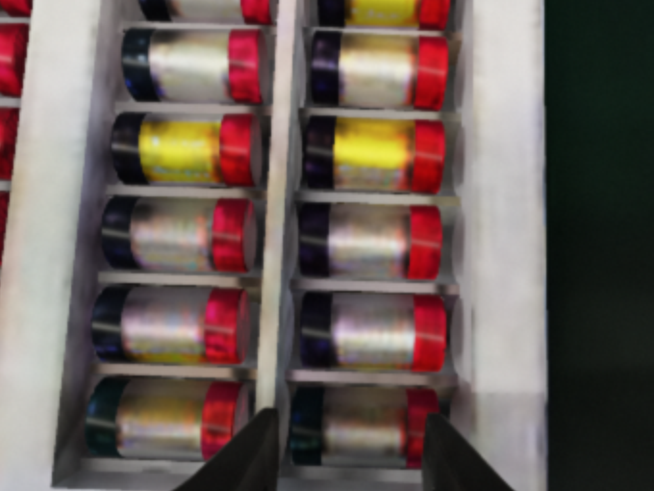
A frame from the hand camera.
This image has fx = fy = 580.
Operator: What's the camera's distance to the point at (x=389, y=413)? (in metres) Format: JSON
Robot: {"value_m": 0.130}
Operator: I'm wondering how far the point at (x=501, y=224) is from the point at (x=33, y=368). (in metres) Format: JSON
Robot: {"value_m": 0.111}
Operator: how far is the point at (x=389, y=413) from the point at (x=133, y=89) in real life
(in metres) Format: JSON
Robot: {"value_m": 0.102}
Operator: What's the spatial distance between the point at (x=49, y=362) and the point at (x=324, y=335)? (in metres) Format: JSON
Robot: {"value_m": 0.062}
